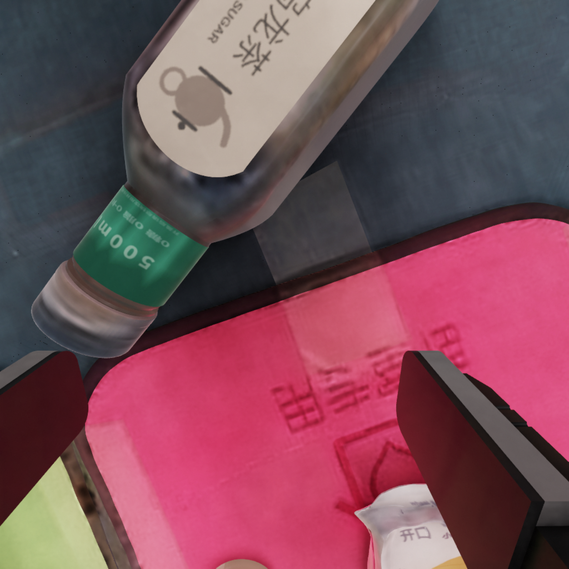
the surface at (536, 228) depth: 14.6 cm
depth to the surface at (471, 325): 14.8 cm
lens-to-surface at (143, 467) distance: 15.1 cm
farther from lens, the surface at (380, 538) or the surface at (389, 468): the surface at (389, 468)
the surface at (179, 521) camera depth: 15.3 cm
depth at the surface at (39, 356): 6.4 cm
